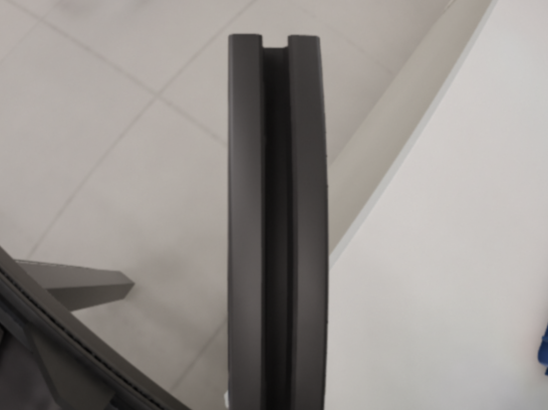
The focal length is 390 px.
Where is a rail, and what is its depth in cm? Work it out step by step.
Position in the image: (261, 385)
Edges: (227, 287), (328, 287)
Size in pixels = 328 - 227 = 101 px
True size: about 2.0 cm
Depth = focal length * true size / size in pixels = 390 * 2.0 / 101 = 7.7 cm
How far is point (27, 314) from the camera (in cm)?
18.5
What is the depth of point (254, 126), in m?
0.074
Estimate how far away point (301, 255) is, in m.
0.074
